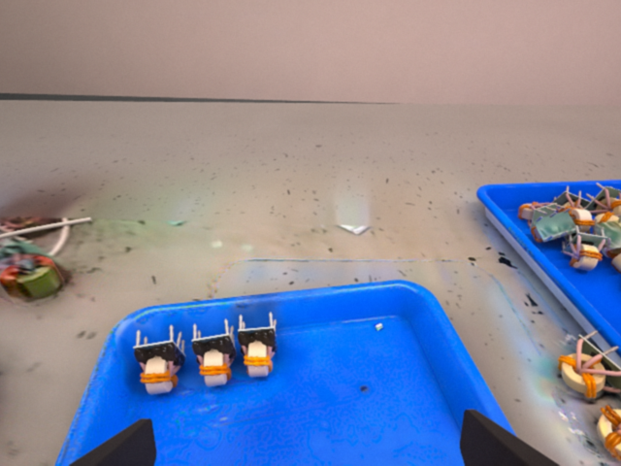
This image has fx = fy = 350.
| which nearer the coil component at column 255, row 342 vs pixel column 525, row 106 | the coil component at column 255, row 342 |
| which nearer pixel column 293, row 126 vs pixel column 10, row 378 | pixel column 10, row 378 |
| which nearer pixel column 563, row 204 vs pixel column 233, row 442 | pixel column 233, row 442 |
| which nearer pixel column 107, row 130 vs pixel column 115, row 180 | pixel column 115, row 180 |
